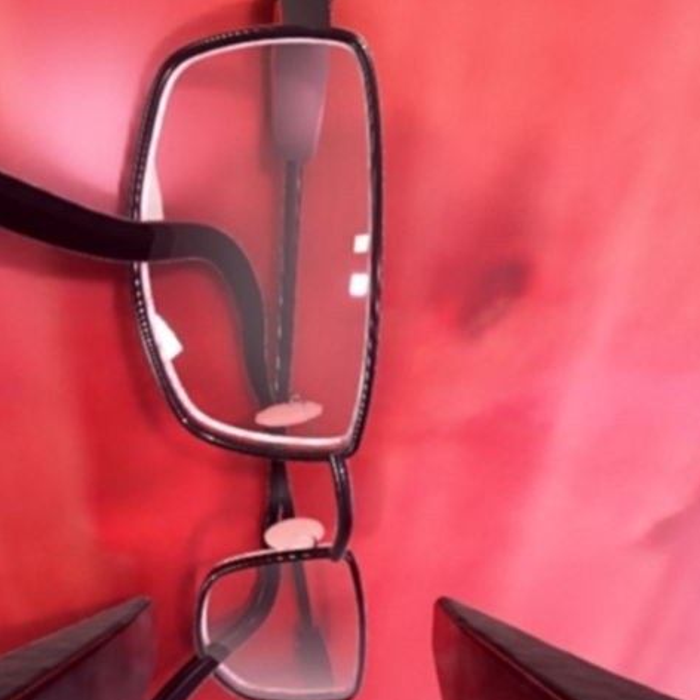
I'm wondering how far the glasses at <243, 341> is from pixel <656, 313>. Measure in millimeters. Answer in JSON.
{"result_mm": 84}
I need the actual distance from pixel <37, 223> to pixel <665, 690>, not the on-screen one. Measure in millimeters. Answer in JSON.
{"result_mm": 250}
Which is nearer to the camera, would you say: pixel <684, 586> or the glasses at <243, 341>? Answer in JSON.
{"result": "glasses at <243, 341>"}
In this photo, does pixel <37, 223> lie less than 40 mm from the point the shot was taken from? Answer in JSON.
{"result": false}
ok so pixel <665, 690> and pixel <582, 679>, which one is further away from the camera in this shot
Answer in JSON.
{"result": "pixel <665, 690>"}
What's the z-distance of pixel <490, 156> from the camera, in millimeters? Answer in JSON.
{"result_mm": 93}
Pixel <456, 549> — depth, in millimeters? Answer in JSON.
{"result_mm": 137}
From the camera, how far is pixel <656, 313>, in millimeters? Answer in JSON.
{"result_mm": 127}
